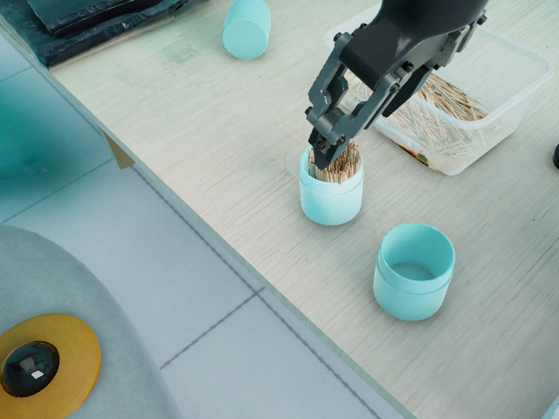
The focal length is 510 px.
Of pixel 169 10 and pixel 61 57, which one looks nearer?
pixel 61 57

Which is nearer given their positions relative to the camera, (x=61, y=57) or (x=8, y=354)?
(x=8, y=354)

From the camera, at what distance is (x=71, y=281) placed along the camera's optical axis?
1.488 feet

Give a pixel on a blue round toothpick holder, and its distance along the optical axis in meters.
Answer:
(317, 204), 0.404 meters

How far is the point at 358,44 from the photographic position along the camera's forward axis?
0.806 feet

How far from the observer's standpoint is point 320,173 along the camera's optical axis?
38.3 centimetres

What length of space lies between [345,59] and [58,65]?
0.47m

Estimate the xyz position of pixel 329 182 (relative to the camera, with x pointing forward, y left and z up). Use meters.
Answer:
(0.384, -0.038, 0.021)

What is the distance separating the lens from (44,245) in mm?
489

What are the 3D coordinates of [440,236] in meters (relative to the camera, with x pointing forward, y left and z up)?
(0.347, -0.110, -0.018)

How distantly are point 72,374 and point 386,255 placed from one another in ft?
0.82

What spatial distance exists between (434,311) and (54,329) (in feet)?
0.96

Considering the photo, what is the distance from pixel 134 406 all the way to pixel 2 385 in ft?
0.32

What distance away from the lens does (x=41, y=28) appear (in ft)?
2.00

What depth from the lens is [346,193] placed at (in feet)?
1.28

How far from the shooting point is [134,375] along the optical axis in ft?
1.32

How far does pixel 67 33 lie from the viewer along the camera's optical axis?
0.60 metres

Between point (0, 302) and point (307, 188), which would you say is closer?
point (307, 188)
